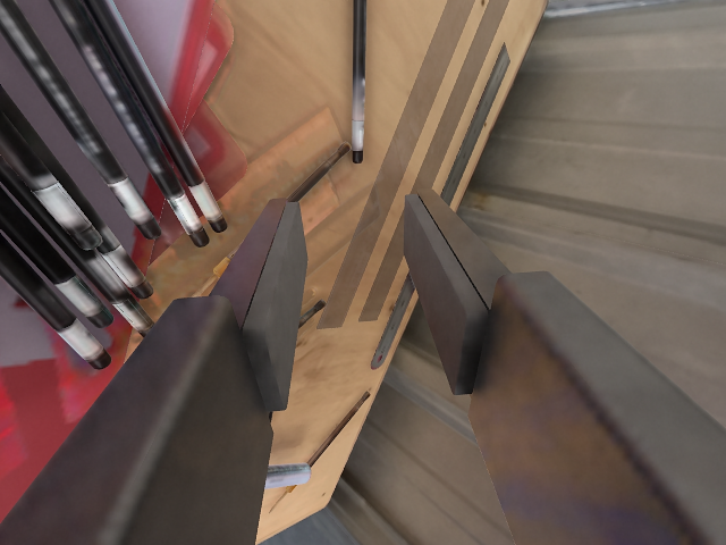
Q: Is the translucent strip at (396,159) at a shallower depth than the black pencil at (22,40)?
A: no
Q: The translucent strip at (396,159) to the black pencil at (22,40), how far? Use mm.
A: 193 millimeters
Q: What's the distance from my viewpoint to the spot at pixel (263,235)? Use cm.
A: 6.6 centimeters
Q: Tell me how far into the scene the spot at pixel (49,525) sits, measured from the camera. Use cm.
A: 2.0 centimeters
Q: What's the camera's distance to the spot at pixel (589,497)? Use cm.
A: 2.7 centimeters
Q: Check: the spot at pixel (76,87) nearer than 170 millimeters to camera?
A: yes
